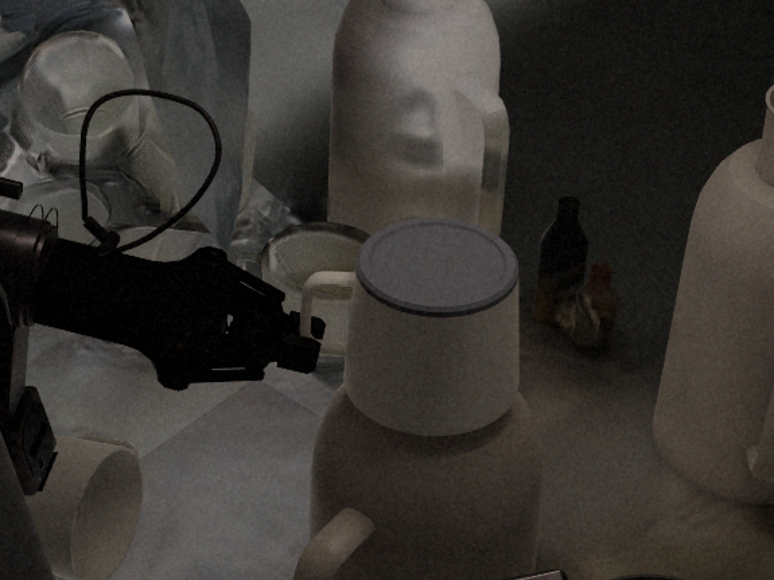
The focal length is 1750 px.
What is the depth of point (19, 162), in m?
1.37
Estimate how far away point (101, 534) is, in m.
1.15
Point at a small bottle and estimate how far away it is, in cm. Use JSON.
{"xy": [603, 307], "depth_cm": 128.8}
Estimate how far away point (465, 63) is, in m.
1.26
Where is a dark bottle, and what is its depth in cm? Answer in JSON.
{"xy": [571, 272], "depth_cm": 130.9}
